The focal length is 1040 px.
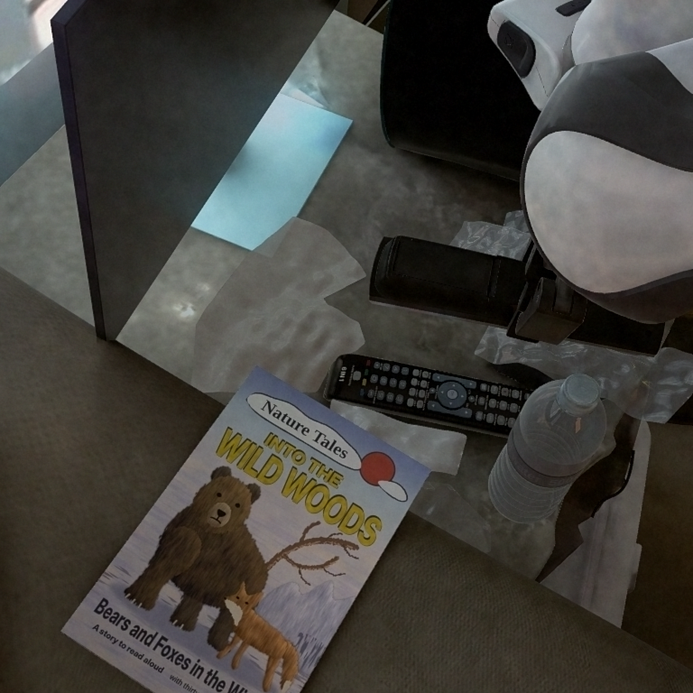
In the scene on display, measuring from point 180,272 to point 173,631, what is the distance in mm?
407

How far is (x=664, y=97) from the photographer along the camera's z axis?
34.6cm

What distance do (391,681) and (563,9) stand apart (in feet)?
1.393

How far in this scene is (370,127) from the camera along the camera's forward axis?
1.090 meters

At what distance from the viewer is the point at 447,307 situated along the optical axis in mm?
682

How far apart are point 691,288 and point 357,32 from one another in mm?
875

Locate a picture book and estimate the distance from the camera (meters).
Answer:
[329,496], 0.730 meters

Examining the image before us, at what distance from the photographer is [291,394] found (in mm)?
762

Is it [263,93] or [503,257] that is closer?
[503,257]

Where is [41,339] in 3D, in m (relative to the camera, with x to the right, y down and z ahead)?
(-0.228, -0.005, 0.781)

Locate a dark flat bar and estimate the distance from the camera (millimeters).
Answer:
(448, 303), 680 millimeters

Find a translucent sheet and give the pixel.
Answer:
(267, 289)

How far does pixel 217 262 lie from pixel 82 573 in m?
0.380

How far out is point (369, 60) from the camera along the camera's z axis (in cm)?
113.5

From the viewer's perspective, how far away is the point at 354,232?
3.359 ft

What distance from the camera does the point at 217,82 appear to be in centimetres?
78.7

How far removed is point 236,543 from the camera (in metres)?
0.705

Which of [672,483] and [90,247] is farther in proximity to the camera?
[672,483]

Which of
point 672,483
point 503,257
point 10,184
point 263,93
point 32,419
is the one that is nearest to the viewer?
point 503,257

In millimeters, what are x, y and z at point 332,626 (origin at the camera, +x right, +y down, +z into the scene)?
(-9, 184, 686)

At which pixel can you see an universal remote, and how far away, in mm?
[399,381], 917 mm

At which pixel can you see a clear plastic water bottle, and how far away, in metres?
(554, 452), 0.756 metres
